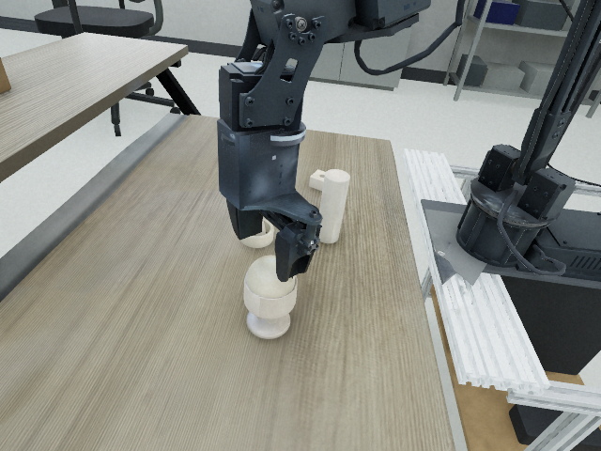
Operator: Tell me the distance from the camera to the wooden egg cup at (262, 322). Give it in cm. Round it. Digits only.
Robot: 35
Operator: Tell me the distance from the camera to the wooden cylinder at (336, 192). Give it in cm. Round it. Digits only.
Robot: 42
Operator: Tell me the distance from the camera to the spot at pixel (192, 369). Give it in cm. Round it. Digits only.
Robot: 32
